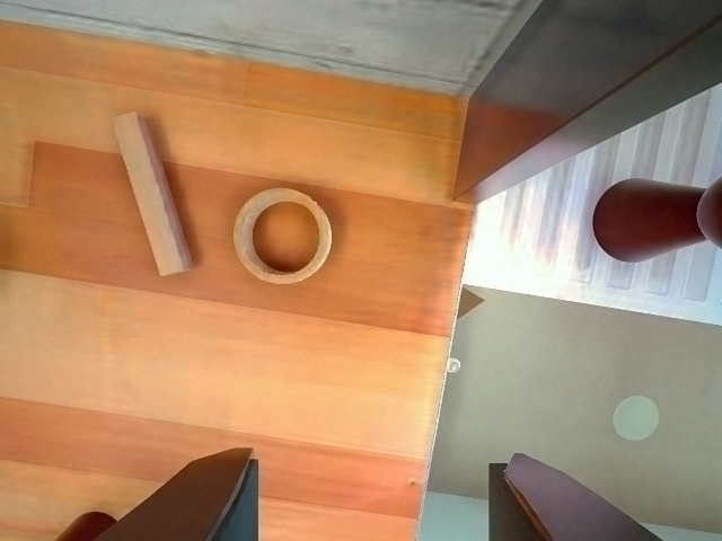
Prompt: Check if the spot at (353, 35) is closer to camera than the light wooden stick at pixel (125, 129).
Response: yes

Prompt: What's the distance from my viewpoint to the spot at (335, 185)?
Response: 171 mm

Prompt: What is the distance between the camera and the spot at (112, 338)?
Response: 175 mm

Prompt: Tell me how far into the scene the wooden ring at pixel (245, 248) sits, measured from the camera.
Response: 158 mm

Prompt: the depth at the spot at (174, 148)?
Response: 169 mm

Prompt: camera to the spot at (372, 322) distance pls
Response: 175 mm

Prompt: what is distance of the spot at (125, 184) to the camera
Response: 170 mm

